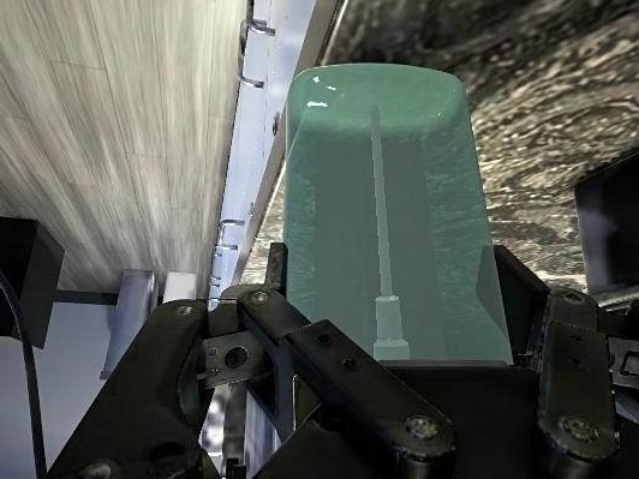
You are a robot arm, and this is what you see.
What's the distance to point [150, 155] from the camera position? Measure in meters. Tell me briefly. Depth: 1.72 meters.
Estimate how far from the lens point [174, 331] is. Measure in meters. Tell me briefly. 0.10 meters.
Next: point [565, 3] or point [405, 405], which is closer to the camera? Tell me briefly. I'd say point [405, 405].
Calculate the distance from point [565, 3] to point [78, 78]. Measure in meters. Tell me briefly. 1.49 meters or so.
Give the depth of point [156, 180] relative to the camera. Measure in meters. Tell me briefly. Estimated at 1.91 meters.
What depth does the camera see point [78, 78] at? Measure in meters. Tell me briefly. Point [78, 78] sits about 1.33 meters away.
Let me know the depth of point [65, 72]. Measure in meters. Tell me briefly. Roughly 1.31 meters from the viewpoint.
